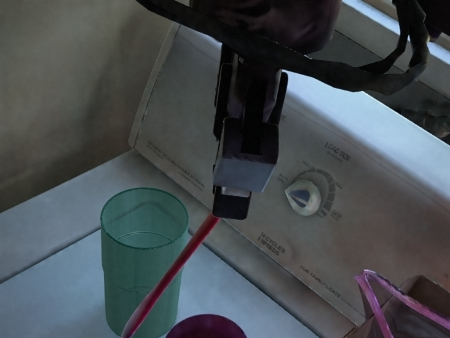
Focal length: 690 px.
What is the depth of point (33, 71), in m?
0.779
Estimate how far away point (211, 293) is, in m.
0.744
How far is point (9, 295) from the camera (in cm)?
69.4
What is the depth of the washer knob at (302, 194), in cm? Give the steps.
True size ≈ 3.8 cm
Edges: (295, 182), (314, 212)
Size in the image = √((314 - 295)² + (212 - 182)²) = 36 px
Distance = focal length × true size / size in the image = 690 × 3.8 / 36 = 72.8 cm
